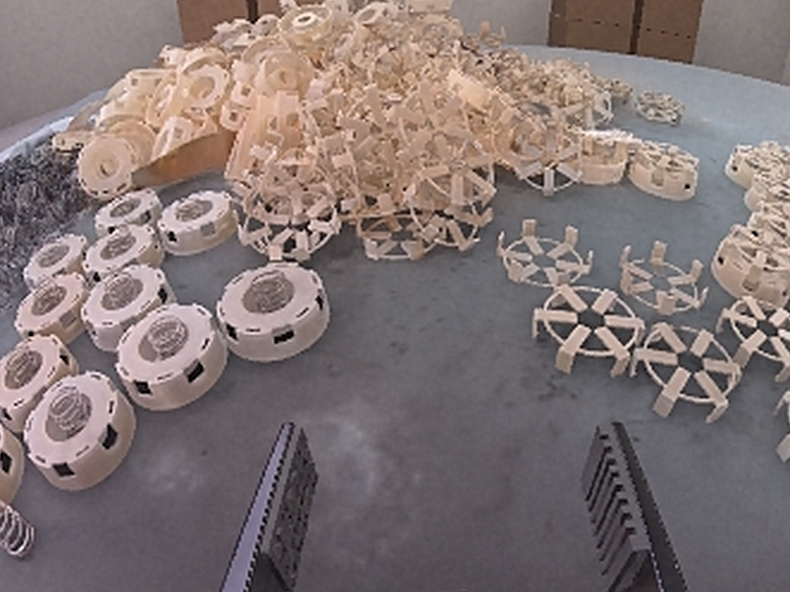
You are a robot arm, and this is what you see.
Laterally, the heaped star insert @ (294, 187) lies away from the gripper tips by 11.3 centimeters to the left.
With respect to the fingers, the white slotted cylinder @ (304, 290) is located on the left.
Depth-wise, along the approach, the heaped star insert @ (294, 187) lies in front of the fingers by 24.5 centimeters.
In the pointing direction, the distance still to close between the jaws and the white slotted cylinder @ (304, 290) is 14.6 centimeters.
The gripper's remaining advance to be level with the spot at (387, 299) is 16.4 centimeters.
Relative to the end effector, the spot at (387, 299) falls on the left.
